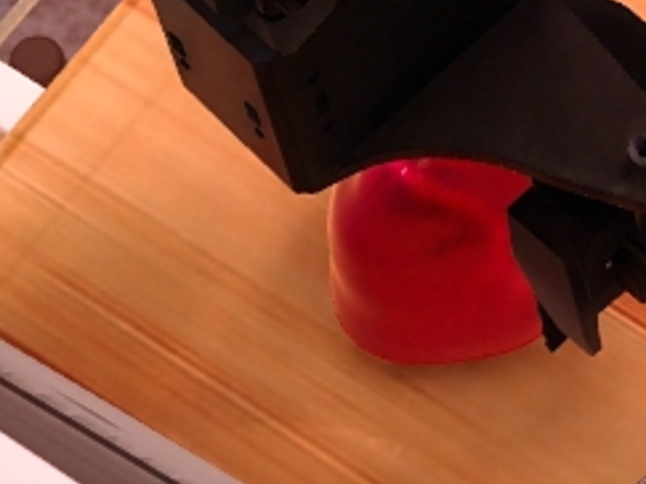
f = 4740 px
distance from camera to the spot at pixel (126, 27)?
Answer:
about 82.1 cm
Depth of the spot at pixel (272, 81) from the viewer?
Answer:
about 63.1 cm
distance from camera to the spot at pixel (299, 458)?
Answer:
about 77.9 cm
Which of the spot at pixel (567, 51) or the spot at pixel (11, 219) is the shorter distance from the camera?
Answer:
the spot at pixel (567, 51)
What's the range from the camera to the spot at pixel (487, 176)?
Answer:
about 75.5 cm
